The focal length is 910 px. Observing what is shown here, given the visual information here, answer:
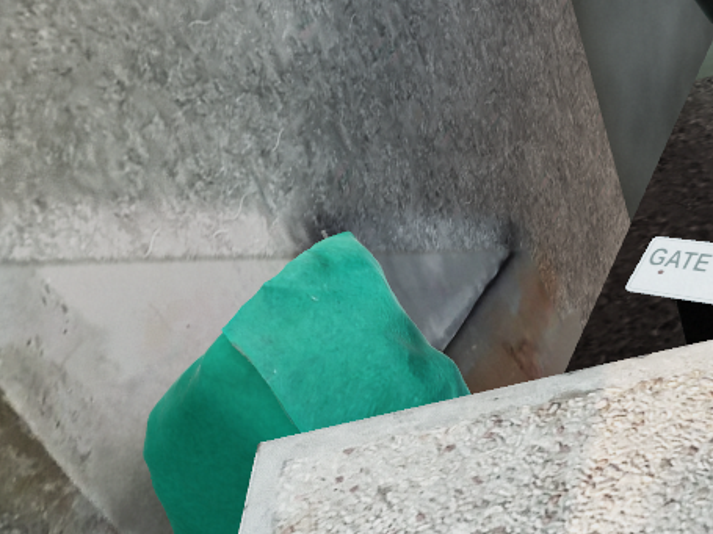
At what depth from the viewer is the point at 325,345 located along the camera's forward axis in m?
0.937

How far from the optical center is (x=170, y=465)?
3.374ft

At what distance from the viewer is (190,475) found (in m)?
1.018

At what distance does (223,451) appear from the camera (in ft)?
3.211

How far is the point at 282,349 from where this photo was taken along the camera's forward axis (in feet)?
3.034

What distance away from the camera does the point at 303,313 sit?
95.2 centimetres

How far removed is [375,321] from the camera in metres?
0.976

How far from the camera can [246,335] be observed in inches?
35.84

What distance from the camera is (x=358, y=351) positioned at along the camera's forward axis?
0.950 metres

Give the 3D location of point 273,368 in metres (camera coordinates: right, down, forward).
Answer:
(-0.078, 0.097, 0.906)

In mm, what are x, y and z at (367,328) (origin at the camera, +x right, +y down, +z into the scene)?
(13, 63, 966)
